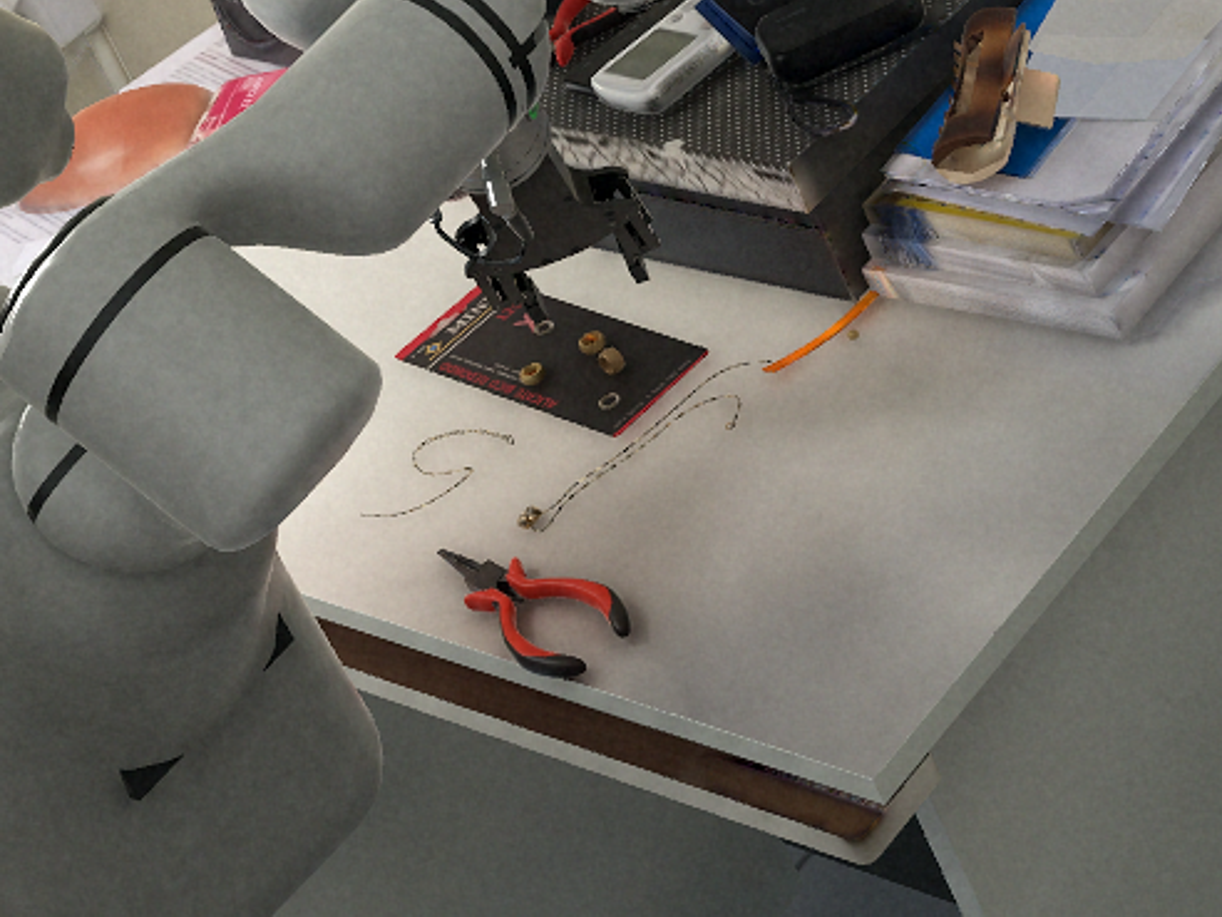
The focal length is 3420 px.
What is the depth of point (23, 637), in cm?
119.9
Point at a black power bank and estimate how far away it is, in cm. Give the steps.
Position in the image: (843, 13)
Opposite edges: (775, 85), (923, 16)
Span in pixels = √((923 - 775)² + (85 - 16)²) = 163 px
Actual span ≈ 8.6 cm
Distance from the camera = focal length · actual span / span in pixels = 3420 · 8.6 / 163 = 180.4 cm
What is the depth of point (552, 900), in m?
2.613
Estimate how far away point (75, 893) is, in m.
1.284
